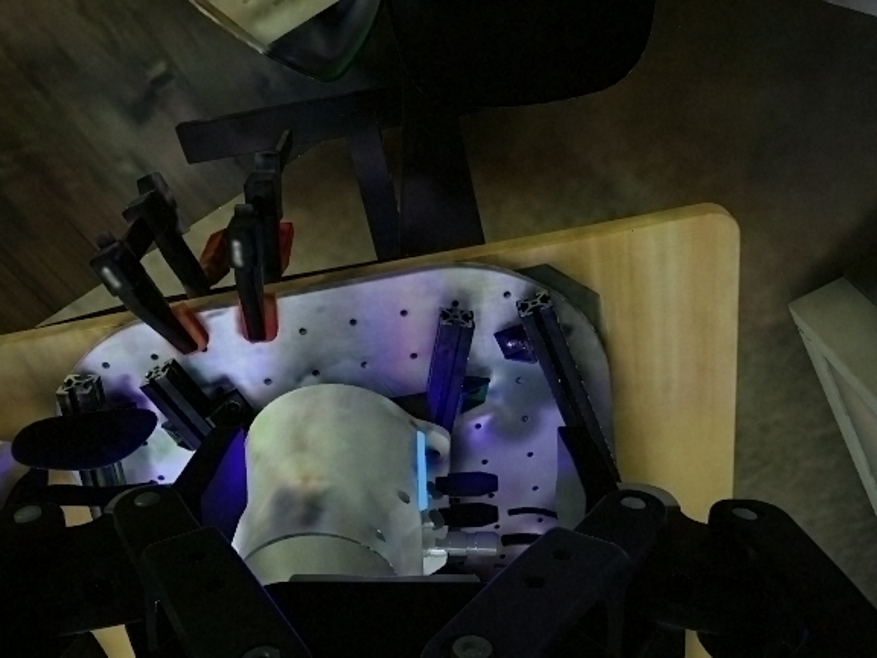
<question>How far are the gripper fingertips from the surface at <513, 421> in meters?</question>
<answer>0.448m.</answer>
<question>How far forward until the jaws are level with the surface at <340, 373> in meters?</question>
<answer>0.394m.</answer>
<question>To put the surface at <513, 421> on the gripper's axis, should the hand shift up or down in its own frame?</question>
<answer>Down.</answer>
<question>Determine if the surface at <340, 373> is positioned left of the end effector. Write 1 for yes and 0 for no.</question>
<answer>1</answer>
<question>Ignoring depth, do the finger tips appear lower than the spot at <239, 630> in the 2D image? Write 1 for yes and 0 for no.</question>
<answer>0.</answer>
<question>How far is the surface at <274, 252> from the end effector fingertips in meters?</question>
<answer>0.446m.</answer>
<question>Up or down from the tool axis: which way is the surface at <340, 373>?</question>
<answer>Down.</answer>
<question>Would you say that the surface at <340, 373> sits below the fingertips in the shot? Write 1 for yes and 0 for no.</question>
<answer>0.</answer>
